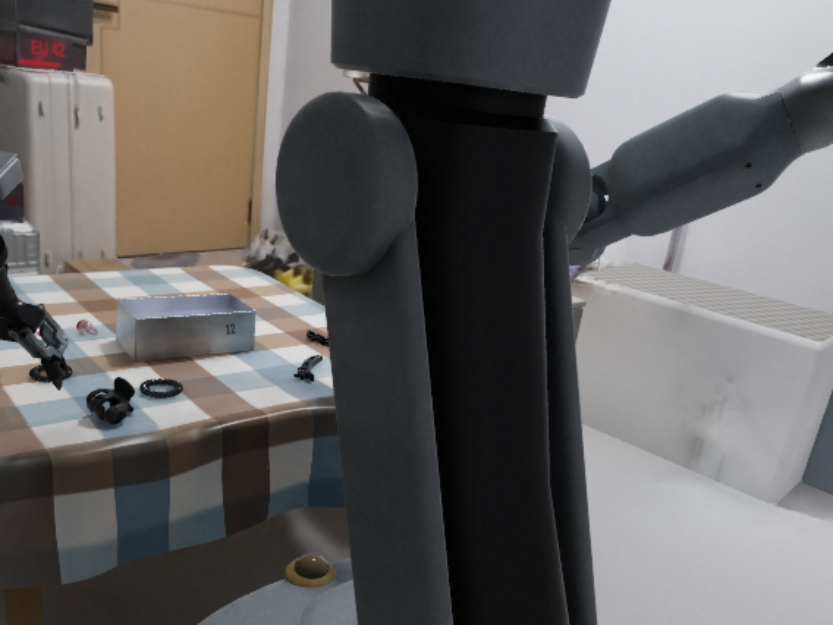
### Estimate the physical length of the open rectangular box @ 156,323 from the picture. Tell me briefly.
It's 21 cm long.

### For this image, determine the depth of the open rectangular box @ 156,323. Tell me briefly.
Estimated at 108 cm.

